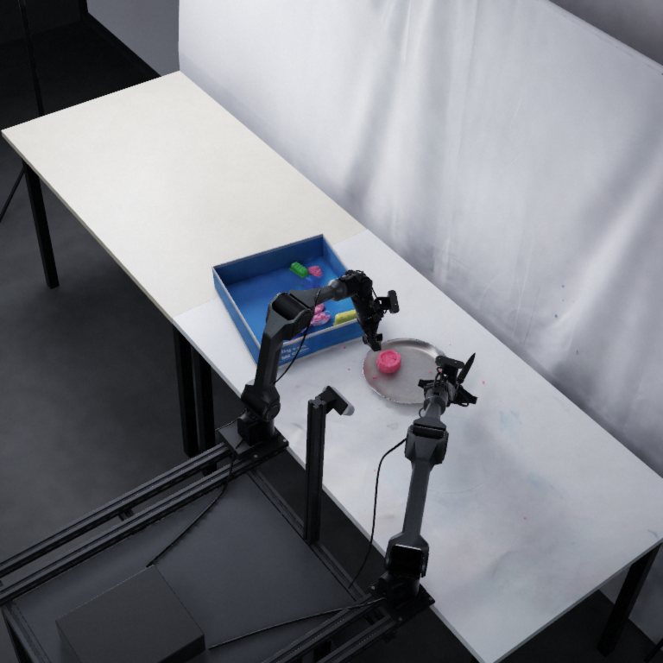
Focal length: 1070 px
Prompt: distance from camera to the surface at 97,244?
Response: 4.60m.

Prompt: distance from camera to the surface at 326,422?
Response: 2.95m.

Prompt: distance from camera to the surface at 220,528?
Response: 2.72m.

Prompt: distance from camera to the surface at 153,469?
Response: 3.75m.

